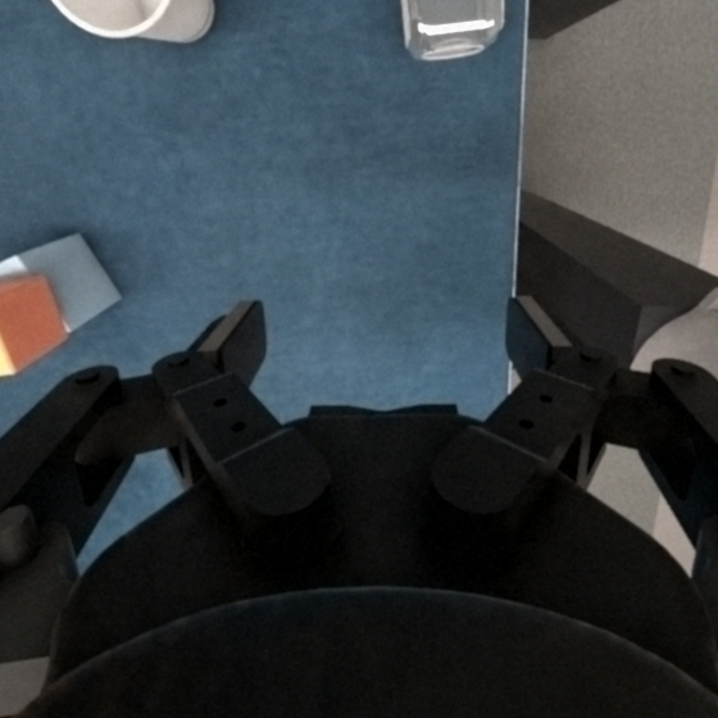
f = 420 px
Operator: how far apart the spot at (232,423) and the spot at (33,160)
A: 20 cm
B: 39 cm
Robot: B: 39 cm
Operator: Of the spot at (232,423) and the spot at (7,281), which sits deeper in the scene?
A: the spot at (7,281)
B: the spot at (232,423)
Robot: A: the spot at (7,281)
Operator: What distance separates the spot at (242,577) from the camera?
A: 7 cm
B: 4 cm
Robot: A: 7 cm
Operator: How far is the spot at (242,577) to the spot at (478,342)?
A: 54 cm
B: 36 cm
C: 83 cm
Robot: B: 36 cm
Operator: camera distance: the spot at (81,55) less than the spot at (33,160)?
A: Yes
B: No
Robot: A: Yes
Operator: Measure the straight-line distance from the spot at (7,281) to the spot at (549,64).
A: 109 cm
B: 170 cm
C: 266 cm
Robot: A: 109 cm
Operator: The spot at (549,64) is how far from the camera?
A: 82 cm
B: 51 cm
Robot: A: 82 cm
Operator: depth of the spot at (478,342)
A: 39 cm
B: 23 cm
Robot: A: 39 cm
